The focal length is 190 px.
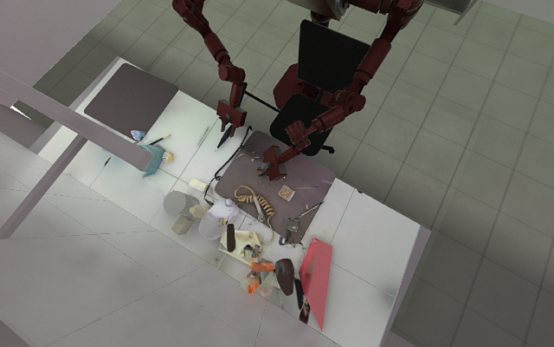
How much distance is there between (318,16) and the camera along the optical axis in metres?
1.002

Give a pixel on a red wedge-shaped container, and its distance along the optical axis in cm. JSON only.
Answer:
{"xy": [317, 265], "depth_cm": 80.1}

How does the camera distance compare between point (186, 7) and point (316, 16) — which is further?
point (316, 16)

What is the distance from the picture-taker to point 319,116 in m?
0.723

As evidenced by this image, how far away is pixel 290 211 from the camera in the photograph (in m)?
0.883

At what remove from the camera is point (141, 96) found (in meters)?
1.100

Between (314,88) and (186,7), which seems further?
(314,88)

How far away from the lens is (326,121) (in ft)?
2.339

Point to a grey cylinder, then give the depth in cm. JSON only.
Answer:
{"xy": [184, 203], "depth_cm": 78.2}

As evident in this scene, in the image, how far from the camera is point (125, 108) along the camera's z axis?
1.087m

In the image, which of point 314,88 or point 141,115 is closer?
point 141,115

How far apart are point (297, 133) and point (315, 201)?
354 mm

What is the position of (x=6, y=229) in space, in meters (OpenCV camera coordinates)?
(-0.596, 0.123, 0.415)

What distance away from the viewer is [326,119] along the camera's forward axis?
0.713 m

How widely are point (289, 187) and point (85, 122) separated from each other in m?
0.725

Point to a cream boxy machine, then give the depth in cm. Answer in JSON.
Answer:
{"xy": [247, 238], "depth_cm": 80.2}

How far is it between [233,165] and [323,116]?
497 millimetres

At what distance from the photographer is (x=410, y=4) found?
0.582m

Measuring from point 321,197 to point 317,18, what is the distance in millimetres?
942

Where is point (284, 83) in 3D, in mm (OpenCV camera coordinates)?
(65, -791, 1663)
